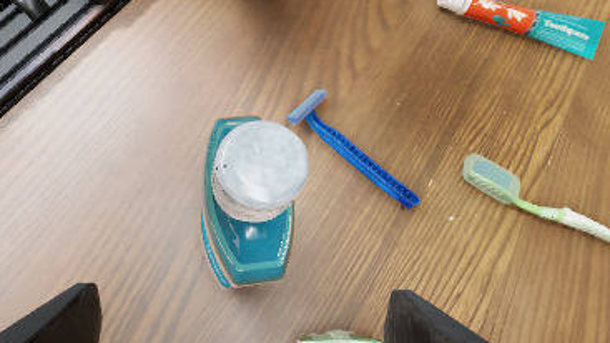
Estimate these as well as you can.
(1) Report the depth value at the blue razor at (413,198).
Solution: 13.1 inches from the camera.
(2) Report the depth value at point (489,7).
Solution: 15.3 inches from the camera.
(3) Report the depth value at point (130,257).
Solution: 10.9 inches from the camera.
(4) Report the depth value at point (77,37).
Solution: 11.9 inches from the camera.
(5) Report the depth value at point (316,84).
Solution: 13.8 inches from the camera.
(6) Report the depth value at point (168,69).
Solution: 12.7 inches from the camera.
